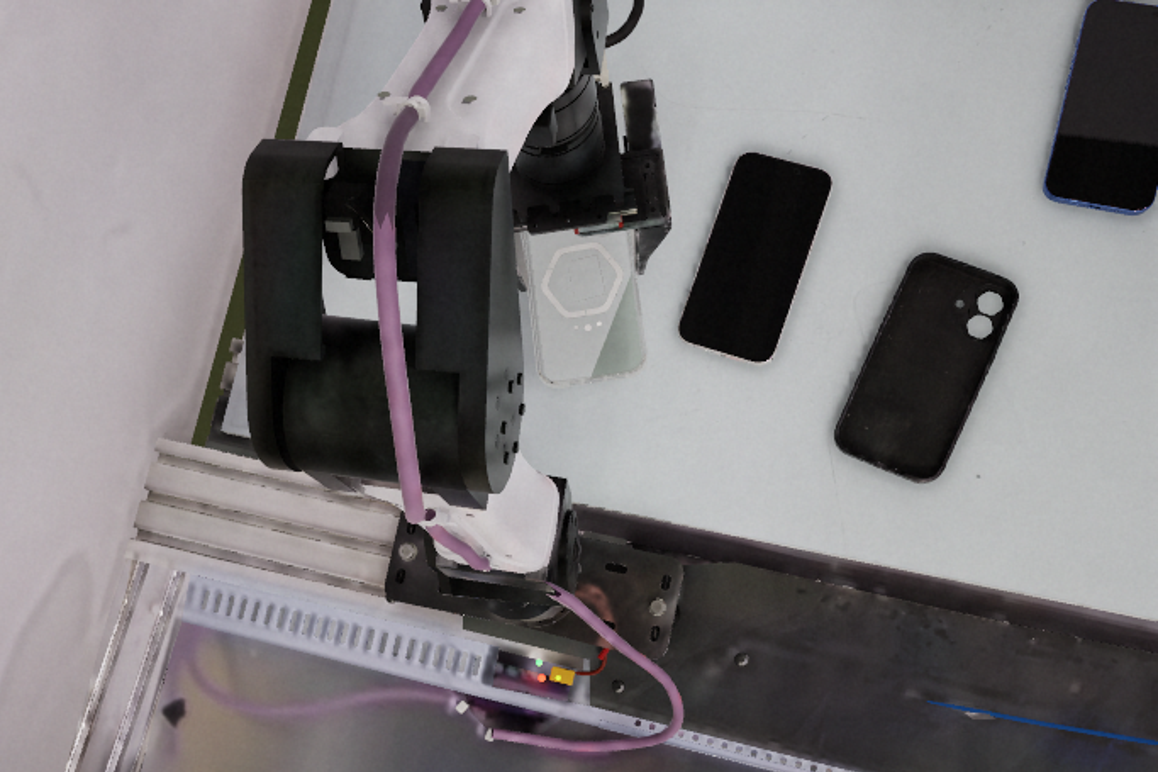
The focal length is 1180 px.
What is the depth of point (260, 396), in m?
0.430
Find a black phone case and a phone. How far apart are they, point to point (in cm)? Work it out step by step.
Black phone case: at (929, 345), depth ≈ 80.9 cm
Phone: at (748, 272), depth ≈ 83.2 cm
Offset in the image plane ≈ 13.1 cm
Depth offset = 83.2 - 80.9 = 2.3 cm
Straight-line distance = √(offset in the image plane² + depth offset²) = √(13.1² + 2.3²) = 13.3 cm
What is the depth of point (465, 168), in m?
0.396
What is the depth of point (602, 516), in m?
0.851
